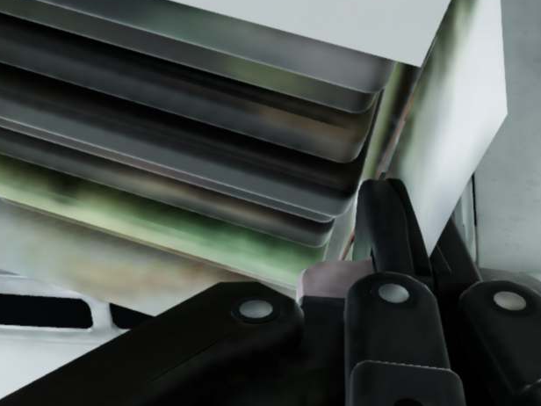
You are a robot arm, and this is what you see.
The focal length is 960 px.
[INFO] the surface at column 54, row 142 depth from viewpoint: 19.2 cm
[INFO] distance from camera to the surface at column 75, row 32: 15.2 cm
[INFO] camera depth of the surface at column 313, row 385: 12.0 cm
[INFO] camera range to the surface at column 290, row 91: 15.0 cm
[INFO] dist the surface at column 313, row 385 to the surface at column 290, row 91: 5.1 cm
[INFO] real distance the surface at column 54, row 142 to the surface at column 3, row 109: 2.0 cm
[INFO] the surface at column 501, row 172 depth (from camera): 53.0 cm
